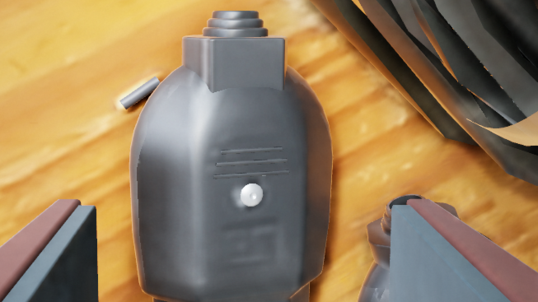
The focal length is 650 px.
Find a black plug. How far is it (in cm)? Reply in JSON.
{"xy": [216, 116], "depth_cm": 12.6}
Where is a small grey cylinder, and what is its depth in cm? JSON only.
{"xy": [129, 99], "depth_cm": 14.1}
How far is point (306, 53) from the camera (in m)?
0.155
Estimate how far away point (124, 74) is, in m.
0.143
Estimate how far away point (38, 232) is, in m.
0.098
